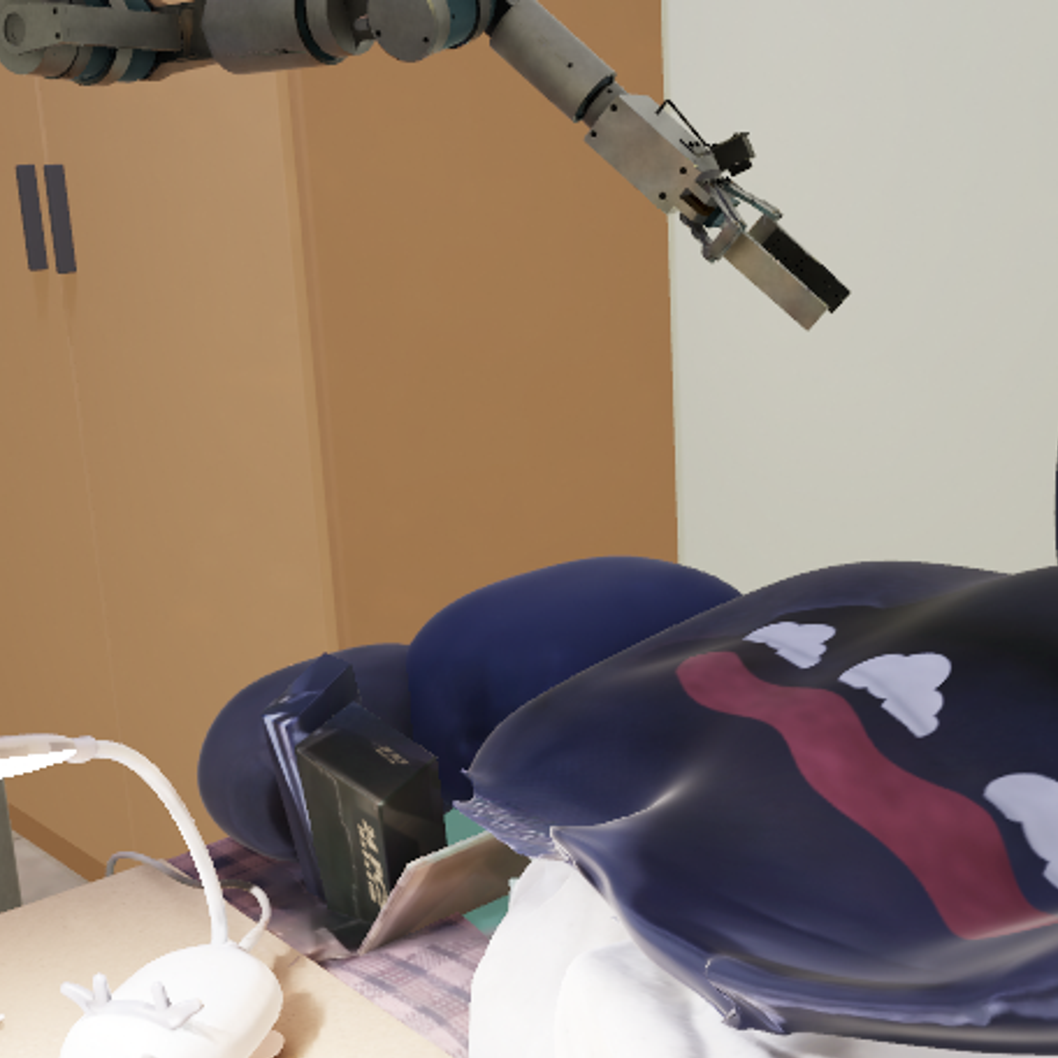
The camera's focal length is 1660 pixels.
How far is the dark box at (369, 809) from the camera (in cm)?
81.8
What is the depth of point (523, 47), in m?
1.191
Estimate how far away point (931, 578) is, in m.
0.851
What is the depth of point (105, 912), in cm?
82.1
